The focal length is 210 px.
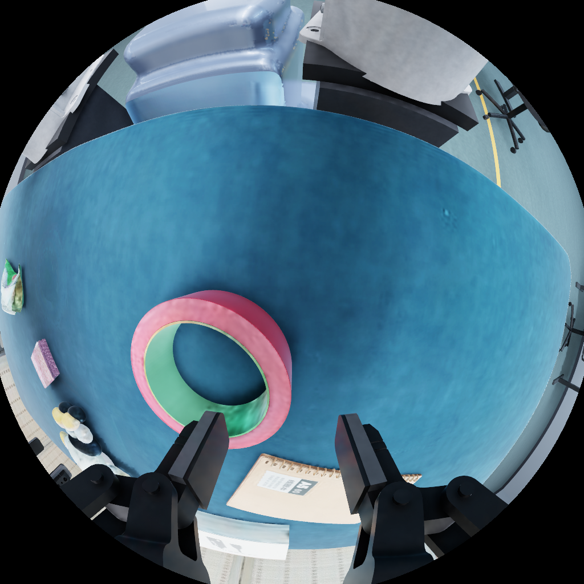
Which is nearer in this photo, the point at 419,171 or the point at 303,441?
the point at 419,171

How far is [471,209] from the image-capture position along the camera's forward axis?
122 mm

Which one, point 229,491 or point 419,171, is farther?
point 229,491

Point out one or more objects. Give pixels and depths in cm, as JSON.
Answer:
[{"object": "white cardboard box", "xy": [279, 528], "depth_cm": 16.6}, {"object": "pink tape roll", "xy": [262, 342], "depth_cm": 9.8}, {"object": "brown spiral notebook", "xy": [264, 494], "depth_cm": 15.5}]

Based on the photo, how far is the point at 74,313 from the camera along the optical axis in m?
0.14

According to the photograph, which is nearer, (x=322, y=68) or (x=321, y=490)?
(x=322, y=68)

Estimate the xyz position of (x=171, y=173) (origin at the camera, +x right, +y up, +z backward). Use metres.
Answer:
(-0.090, 0.089, -0.121)

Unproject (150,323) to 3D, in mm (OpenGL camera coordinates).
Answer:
(-79, -18, -97)

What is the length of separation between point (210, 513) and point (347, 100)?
54.5 cm

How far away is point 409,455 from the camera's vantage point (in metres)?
0.15

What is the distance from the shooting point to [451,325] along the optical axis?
0.439ft

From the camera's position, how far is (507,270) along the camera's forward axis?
127 mm

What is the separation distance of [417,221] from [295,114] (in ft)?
0.39

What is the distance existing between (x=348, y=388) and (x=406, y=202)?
0.461ft

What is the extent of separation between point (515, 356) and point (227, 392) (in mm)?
318

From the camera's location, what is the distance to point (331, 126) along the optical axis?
11.7 cm

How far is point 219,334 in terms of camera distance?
136mm

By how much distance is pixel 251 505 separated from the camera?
0.523 ft
